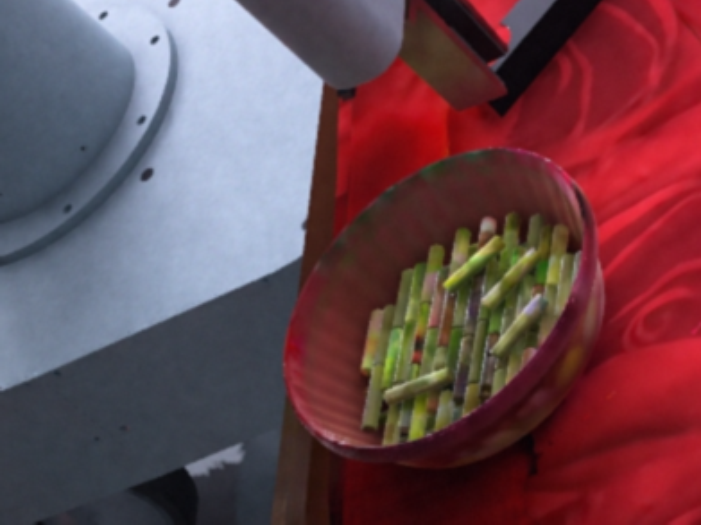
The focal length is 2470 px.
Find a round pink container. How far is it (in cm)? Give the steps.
Location: (504, 189)
Edges: (322, 444), (580, 186)
Apparent span = √((580 - 322)² + (444 - 186)²) = 365 px
True span ≈ 17.5 cm
Depth = focal length × true span / apparent span = 2470 × 17.5 / 365 = 118.4 cm
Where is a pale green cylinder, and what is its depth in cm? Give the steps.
Location: (425, 380)
Edges: (385, 398), (453, 373)
Apparent span = √((453 - 385)² + (398 - 373)²) = 72 px
True span ≈ 3.7 cm
Depth = focal length × true span / apparent span = 2470 × 3.7 / 72 = 126.9 cm
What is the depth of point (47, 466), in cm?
183.6
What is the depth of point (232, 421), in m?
1.797
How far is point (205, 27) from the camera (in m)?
1.914
